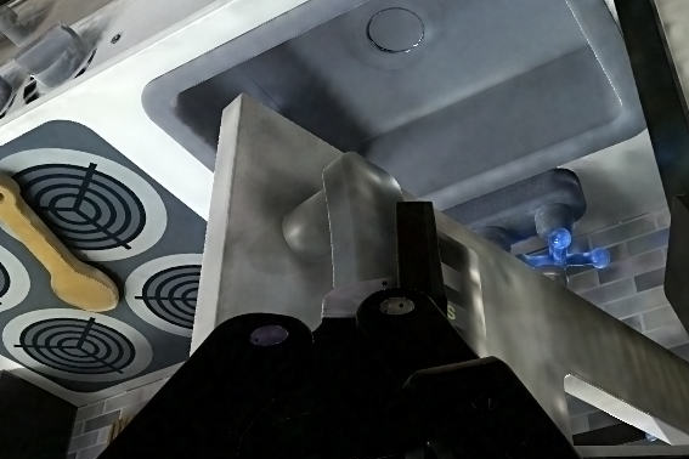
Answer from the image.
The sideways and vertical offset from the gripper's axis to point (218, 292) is 7 centimetres to the left and 1 centimetre down.
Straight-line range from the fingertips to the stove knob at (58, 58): 45 centimetres.
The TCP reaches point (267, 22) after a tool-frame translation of 9 centimetres to the left, 2 centimetres down and 31 centimetres forward.
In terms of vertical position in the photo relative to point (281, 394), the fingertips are further up.
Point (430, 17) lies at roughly 55 centimetres from the camera.
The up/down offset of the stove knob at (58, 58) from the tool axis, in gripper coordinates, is 6 centimetres down.
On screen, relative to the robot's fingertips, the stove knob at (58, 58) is higher.
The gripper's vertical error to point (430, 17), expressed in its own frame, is 3 centimetres down.
